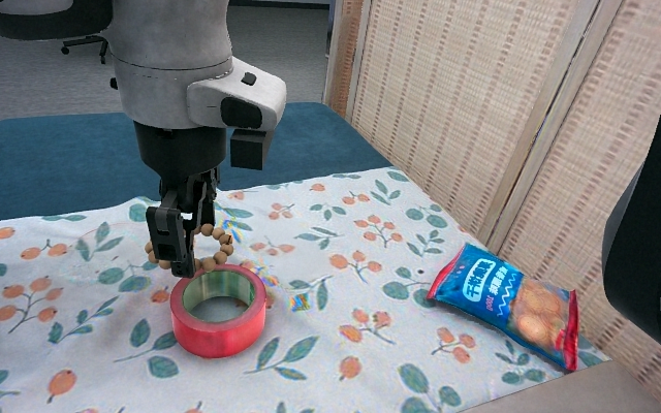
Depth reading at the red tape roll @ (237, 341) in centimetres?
Approximately 43cm
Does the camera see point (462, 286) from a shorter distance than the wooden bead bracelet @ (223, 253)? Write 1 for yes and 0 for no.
0
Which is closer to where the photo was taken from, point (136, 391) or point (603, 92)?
Point (136, 391)
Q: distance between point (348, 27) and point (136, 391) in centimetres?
Approximately 91cm
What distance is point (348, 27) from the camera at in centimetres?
Approximately 102cm
